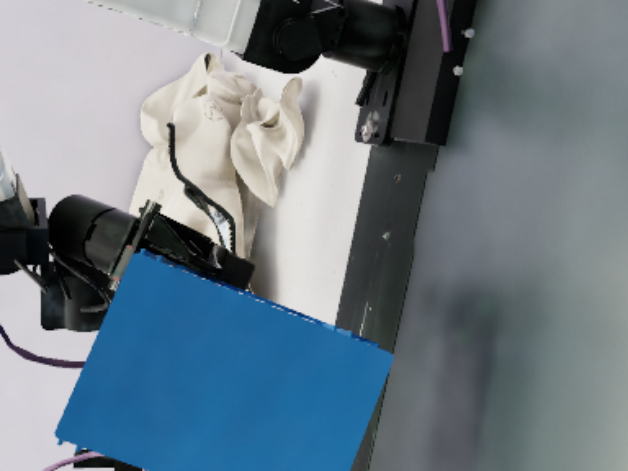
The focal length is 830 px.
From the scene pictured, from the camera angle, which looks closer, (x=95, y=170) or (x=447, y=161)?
(x=447, y=161)

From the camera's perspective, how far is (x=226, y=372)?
0.57 metres

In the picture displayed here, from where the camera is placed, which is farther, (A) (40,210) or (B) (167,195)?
(B) (167,195)

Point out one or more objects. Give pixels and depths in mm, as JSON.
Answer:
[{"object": "blue bin", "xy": [205, 363], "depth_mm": 566}]

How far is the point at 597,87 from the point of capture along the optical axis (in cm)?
55.0

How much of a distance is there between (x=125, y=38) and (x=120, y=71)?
0.06 m

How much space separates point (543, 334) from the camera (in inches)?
22.13

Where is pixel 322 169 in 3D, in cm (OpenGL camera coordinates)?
(1.2, 7.8, -99.1)

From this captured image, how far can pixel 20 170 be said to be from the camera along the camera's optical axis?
1.46m

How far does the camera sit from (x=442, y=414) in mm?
666

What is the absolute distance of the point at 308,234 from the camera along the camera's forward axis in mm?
1004

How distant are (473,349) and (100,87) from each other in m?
1.03

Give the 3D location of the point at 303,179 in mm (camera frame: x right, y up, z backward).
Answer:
(-12, 70, -1046)

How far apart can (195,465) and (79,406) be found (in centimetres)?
8.5

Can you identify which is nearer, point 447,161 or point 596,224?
point 596,224

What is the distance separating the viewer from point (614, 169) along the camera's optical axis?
0.52 m

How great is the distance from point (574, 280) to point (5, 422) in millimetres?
1240

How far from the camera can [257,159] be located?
115.9 cm
